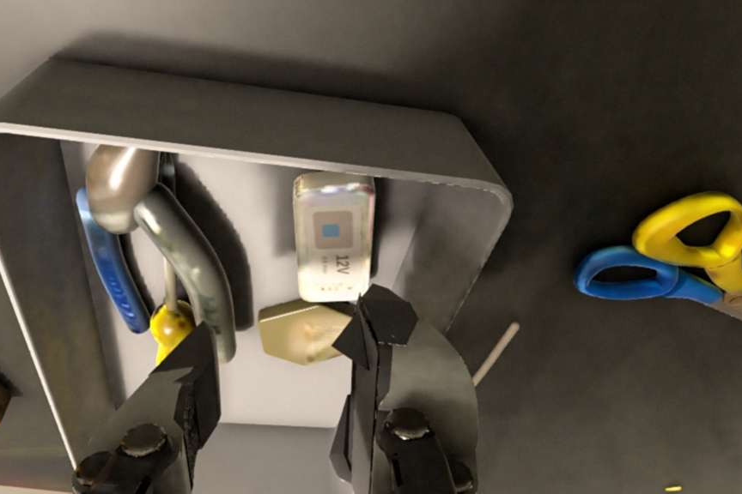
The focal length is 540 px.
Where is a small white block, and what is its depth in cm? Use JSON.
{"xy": [336, 270], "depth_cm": 18.8}
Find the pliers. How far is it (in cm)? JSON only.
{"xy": [124, 206], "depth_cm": 15.4}
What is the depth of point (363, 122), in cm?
14.4
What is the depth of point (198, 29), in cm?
14.2
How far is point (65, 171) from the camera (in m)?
0.168
